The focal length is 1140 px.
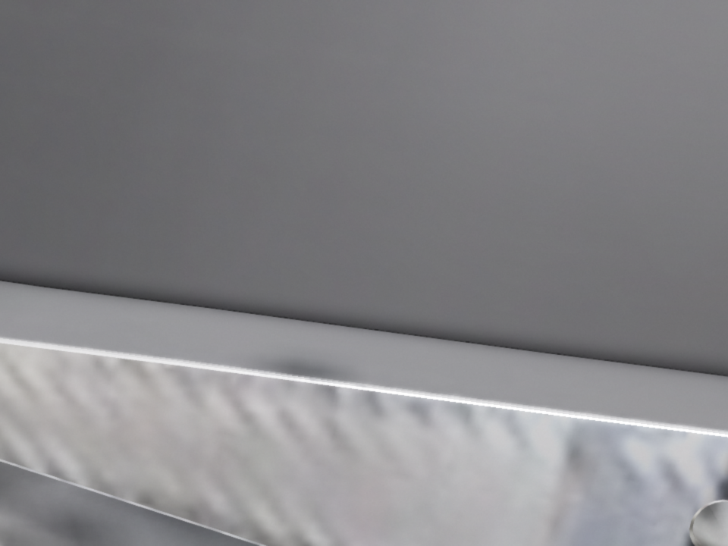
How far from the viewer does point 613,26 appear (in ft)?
0.425

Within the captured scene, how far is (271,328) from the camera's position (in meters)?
0.137

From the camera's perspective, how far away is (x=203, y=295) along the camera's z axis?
140 millimetres

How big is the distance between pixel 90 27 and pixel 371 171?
0.120 ft

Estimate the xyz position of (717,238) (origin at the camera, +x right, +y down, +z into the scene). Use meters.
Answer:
(0.043, -0.004, 0.137)

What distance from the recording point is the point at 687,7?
0.422 feet

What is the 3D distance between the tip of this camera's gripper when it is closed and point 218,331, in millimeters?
21

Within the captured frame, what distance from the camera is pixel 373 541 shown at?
0.424 ft

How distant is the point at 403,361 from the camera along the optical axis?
132mm

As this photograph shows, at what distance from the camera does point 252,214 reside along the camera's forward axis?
0.450 feet

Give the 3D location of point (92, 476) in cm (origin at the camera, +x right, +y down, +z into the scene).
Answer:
(-3.0, 2.3, 12.8)

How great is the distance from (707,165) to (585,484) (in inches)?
1.59

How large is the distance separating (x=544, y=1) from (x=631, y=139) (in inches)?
0.76

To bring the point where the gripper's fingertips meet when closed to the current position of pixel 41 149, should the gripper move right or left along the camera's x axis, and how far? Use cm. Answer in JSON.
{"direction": "left", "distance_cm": 3.8}

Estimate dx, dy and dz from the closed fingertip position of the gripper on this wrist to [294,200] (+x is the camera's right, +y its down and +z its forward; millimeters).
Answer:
(-8, -27, 4)

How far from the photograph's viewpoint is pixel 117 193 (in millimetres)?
137

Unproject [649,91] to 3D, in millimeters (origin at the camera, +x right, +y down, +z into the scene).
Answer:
(33, -21, 132)

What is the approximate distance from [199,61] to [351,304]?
0.035 meters

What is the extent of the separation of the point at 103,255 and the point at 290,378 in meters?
0.032

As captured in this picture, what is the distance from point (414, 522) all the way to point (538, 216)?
0.039 m

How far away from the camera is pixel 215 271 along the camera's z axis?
0.458ft
